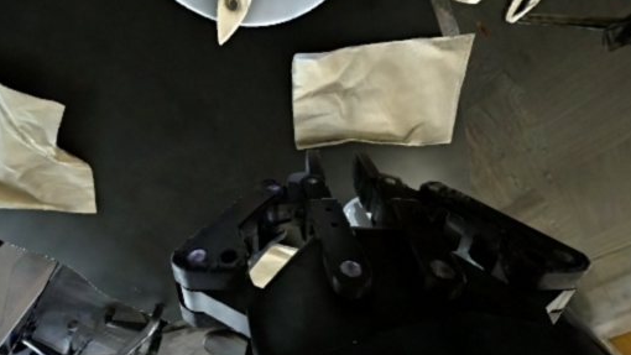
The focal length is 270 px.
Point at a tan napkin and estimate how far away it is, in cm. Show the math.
Position in the image: (361, 81)
Edges: (292, 103), (460, 88)
Size in the image = √((460 - 292)² + (103 - 88)²) = 169 px
Real size ≈ 16.3 cm
Distance = focal length × real size / size in the image = 270 × 16.3 / 169 = 26.0 cm
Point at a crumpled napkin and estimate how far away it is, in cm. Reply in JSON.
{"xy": [52, 179], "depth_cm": 28.7}
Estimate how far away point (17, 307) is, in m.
1.155
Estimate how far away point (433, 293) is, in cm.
7.5
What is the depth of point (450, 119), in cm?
28.0
